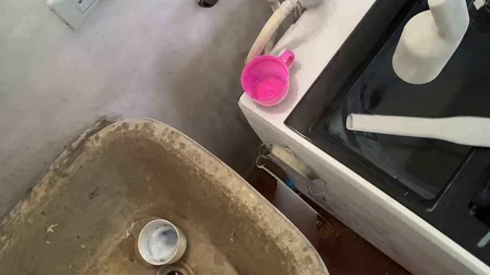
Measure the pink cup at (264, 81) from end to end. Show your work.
Physical size ≈ 8.4 cm
Opposite edges: (260, 104), (270, 54)
Size in the image = √((270 − 260)² + (104 − 54)²) = 51 px
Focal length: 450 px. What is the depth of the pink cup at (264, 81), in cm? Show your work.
Depth = focal length × physical size / size in the image = 450 × 8.4 / 51 = 74.1 cm
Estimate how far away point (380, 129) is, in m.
0.711
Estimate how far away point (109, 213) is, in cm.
86.7
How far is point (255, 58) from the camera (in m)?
0.747
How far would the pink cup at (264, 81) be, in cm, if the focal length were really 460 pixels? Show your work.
Depth = focal length × physical size / size in the image = 460 × 8.4 / 51 = 75.8 cm
